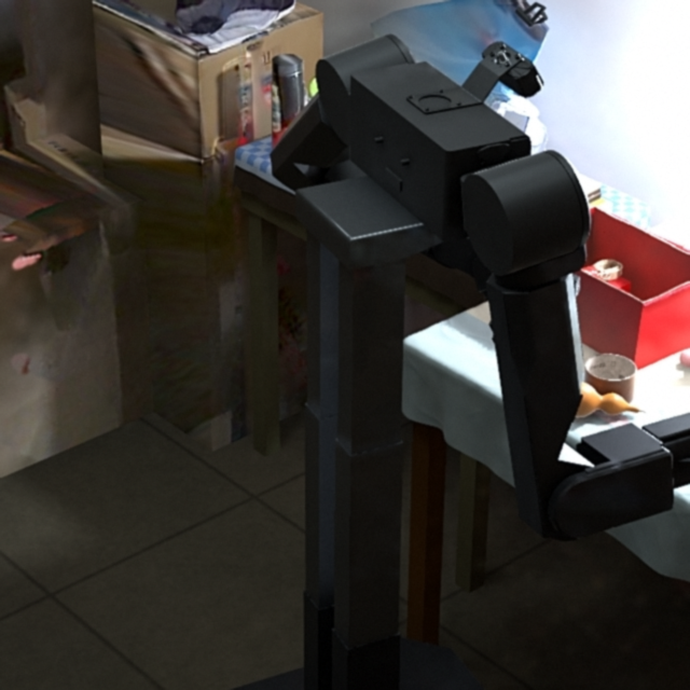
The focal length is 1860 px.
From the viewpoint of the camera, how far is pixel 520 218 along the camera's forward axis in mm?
2053

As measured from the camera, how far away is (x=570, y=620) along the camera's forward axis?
3.497 meters

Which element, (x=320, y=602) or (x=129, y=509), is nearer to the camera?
(x=320, y=602)

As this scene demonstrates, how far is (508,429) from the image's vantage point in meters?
2.234

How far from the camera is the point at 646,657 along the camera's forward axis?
3.406 meters

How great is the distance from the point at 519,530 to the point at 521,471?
5.011 feet

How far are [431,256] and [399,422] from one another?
44.2 centimetres

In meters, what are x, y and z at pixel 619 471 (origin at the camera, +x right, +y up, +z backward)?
(0.328, -0.151, -2.221)

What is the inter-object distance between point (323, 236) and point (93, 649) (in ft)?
4.662

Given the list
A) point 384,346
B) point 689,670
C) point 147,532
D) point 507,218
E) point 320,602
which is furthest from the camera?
point 147,532

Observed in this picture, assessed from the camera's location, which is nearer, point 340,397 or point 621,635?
point 340,397

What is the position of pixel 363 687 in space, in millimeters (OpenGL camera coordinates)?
(26, -470, -2550)

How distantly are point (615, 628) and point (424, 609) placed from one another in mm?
467

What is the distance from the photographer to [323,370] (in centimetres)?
239.1

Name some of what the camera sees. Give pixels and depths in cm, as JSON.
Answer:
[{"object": "orange gourd", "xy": [589, 405], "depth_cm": 274.3}]

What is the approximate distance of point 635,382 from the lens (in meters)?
2.799

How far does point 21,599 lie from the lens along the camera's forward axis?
3539mm

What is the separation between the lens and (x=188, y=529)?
3.738 meters
